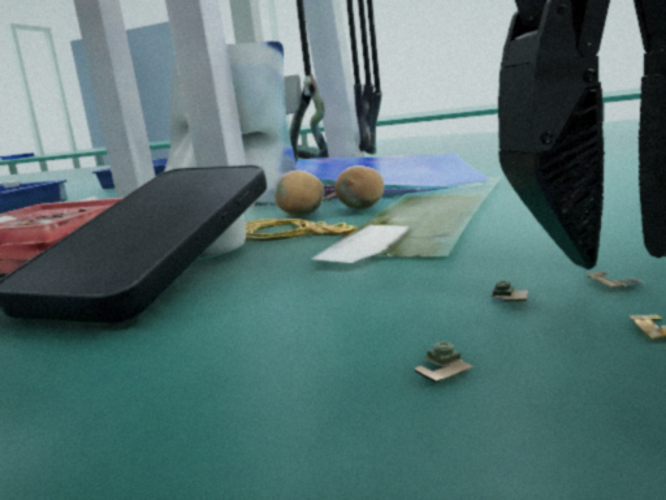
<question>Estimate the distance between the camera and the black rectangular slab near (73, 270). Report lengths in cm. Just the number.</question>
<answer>26.3</answer>
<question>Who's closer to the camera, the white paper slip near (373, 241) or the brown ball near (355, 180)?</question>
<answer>white paper slip</answer>
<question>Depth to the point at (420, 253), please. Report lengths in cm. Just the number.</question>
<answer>30.5</answer>
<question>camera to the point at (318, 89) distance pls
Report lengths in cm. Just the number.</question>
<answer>76.1</answer>
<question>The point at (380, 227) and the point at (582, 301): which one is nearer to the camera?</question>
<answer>point at (582, 301)</answer>
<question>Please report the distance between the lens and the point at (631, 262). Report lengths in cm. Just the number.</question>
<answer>25.5</answer>
